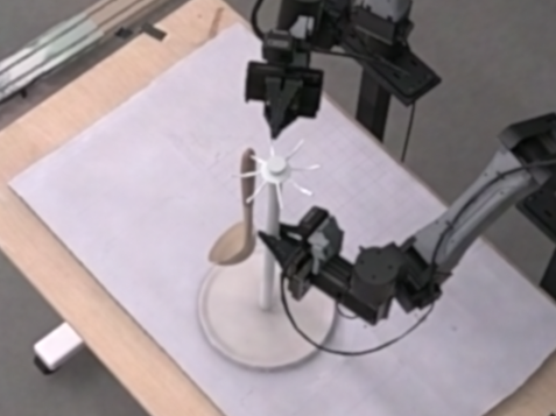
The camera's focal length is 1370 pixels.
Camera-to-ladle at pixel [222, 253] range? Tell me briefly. Somewhere near 6.6 ft.
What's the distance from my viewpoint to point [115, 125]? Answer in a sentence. It's 7.5 ft away.
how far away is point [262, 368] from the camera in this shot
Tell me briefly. Estimated at 6.8 ft.
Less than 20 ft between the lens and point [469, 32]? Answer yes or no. yes
